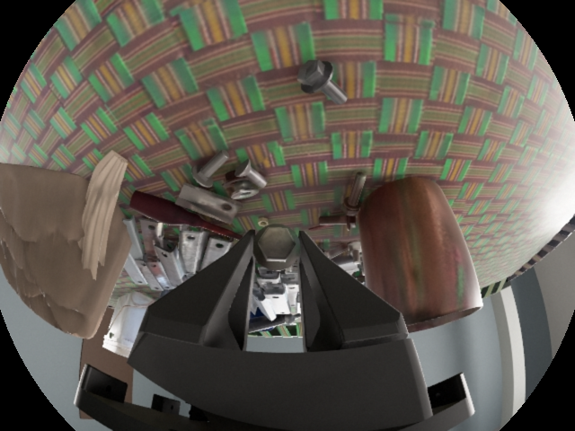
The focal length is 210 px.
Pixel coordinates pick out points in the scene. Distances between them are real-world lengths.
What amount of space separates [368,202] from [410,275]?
0.298ft

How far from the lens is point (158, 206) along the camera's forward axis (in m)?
0.197

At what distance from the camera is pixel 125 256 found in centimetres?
22.5

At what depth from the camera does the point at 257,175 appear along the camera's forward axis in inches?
7.16

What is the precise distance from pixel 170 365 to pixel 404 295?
14.7cm

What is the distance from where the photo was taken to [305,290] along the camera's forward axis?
0.322 ft

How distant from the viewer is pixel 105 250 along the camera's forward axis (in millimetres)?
170

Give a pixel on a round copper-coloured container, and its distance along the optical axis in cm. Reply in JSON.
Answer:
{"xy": [400, 230], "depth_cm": 15.5}

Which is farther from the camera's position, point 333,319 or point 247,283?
point 247,283

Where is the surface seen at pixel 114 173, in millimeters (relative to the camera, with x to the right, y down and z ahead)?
(-170, -41, 153)

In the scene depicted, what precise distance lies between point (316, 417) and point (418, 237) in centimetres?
15.2

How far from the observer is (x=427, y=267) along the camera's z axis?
124mm

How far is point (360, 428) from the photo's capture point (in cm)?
2.3

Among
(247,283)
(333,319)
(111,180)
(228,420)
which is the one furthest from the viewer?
(111,180)

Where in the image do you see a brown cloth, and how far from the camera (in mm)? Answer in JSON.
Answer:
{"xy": [57, 219], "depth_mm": 126}

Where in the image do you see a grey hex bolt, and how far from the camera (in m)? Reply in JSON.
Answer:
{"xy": [283, 253], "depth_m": 0.096}

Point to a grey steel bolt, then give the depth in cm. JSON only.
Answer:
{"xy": [208, 170], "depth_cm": 16.4}

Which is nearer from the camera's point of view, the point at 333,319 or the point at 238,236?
the point at 333,319

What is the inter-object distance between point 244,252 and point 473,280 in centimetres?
16.8

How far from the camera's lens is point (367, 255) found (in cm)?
18.2

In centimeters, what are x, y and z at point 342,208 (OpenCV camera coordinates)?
(5.8, -0.7, 21.2)

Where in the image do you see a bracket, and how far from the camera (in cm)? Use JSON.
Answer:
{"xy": [280, 298], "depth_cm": 29.9}
